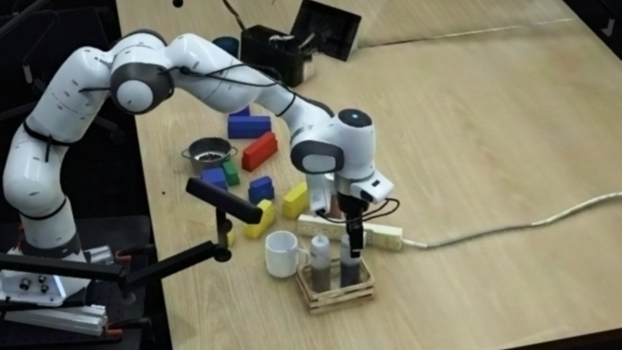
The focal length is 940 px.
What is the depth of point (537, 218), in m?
2.42
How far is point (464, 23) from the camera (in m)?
3.23
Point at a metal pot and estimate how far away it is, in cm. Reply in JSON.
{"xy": [202, 149], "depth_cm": 268.1}
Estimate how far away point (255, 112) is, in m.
2.85
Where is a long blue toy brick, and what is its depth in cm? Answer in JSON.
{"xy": [242, 125], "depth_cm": 272.0}
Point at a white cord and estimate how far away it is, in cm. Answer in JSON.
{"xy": [554, 217], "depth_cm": 240.8}
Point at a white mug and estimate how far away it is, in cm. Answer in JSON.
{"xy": [284, 258], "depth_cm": 223.7}
